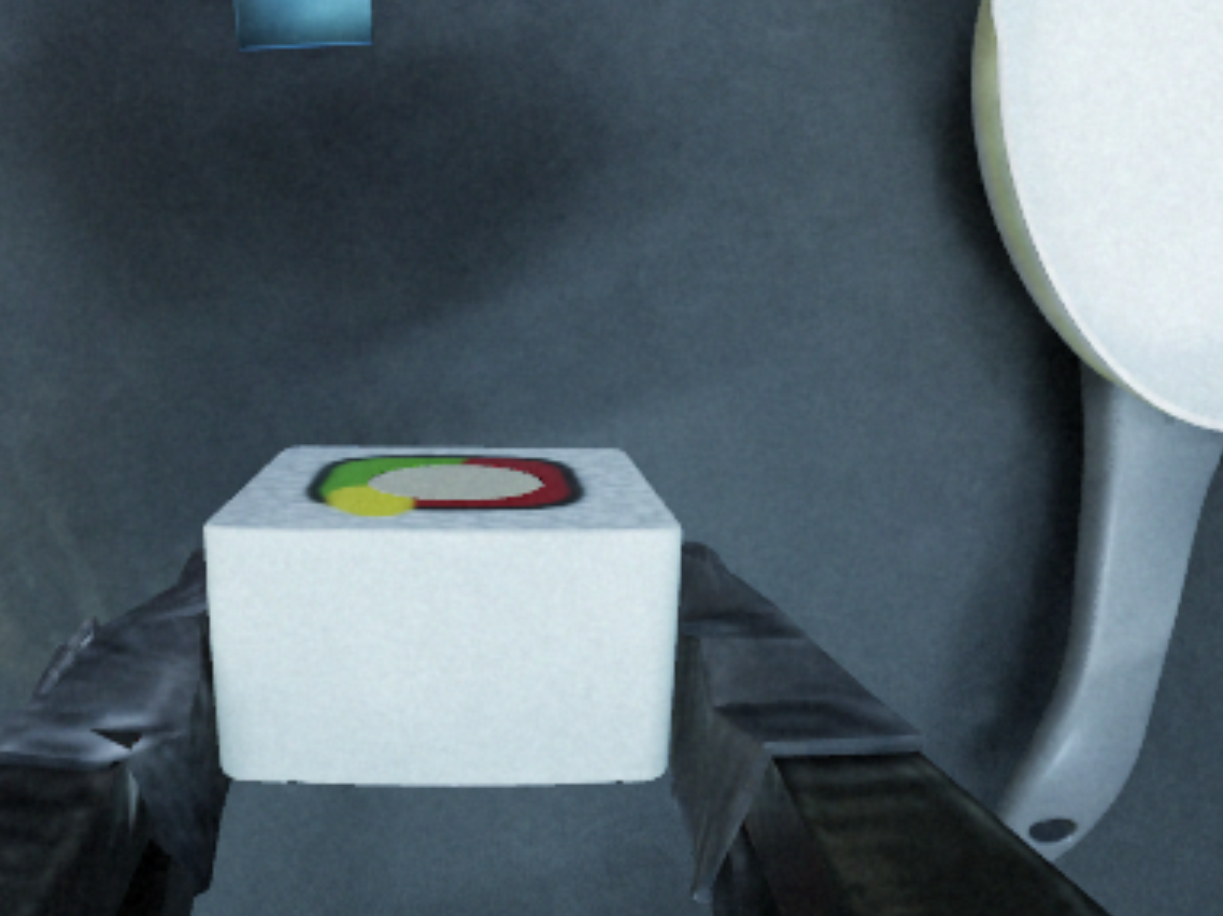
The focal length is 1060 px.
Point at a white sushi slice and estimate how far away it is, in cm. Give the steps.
Location: (333, 591)
Opposite edges: (210, 614), (677, 619)
Apparent size = sqrt((677 - 210)**2 + (619 - 614)**2) = 467 px
Real size ~ 3.6 cm
Distance = focal length * real size / apparent size = 1060 * 3.6 / 467 = 8.2 cm
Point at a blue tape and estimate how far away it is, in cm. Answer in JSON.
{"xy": [275, 1], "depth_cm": 18.1}
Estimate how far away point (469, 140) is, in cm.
18.5
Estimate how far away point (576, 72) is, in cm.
18.4
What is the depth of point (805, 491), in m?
0.19
